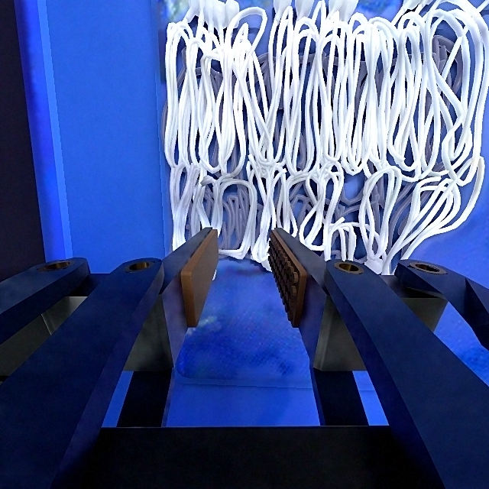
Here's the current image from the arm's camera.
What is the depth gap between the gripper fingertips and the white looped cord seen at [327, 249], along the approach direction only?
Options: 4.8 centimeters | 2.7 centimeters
4.8 centimeters
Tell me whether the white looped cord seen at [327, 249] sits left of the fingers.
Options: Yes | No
No
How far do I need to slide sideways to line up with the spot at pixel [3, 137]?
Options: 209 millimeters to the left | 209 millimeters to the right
209 millimeters to the left
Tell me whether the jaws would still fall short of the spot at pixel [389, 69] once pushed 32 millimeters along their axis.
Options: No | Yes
Yes
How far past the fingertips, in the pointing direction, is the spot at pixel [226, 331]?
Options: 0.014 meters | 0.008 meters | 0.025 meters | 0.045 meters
0.045 meters
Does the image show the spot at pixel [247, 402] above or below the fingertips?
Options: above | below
below
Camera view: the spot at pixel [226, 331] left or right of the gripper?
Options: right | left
left
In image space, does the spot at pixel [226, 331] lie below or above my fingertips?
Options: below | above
below
